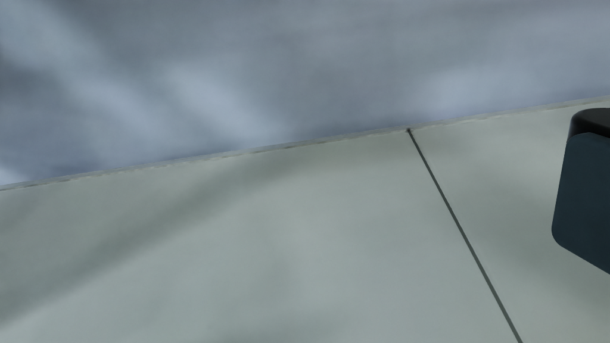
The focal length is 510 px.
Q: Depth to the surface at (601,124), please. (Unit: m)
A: 0.087m
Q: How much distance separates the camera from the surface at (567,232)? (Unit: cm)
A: 9.1cm
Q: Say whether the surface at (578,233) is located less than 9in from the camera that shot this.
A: Yep
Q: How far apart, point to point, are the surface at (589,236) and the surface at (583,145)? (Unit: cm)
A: 1.6cm
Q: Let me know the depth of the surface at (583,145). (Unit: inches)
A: 3.3in
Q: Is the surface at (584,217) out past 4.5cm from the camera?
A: Yep
